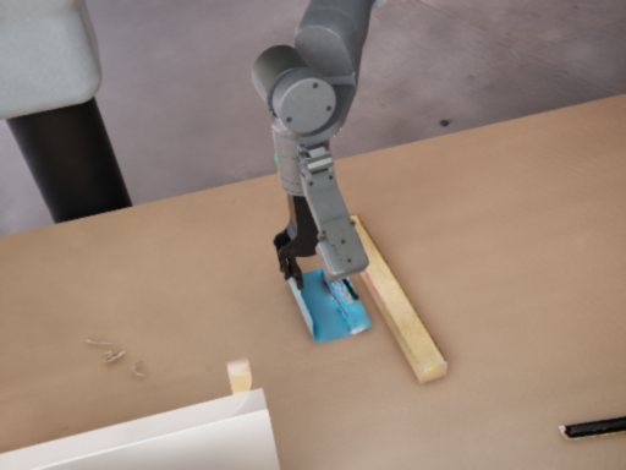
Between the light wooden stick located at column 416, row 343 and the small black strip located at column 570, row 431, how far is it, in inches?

7.7 inches.

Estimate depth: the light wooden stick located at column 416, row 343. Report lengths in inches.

33.7 inches.

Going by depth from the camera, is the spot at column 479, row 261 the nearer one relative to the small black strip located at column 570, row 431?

No.

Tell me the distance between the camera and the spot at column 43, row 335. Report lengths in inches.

36.4 inches.

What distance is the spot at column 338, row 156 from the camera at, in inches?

90.3 inches.

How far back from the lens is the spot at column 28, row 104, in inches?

37.1 inches.

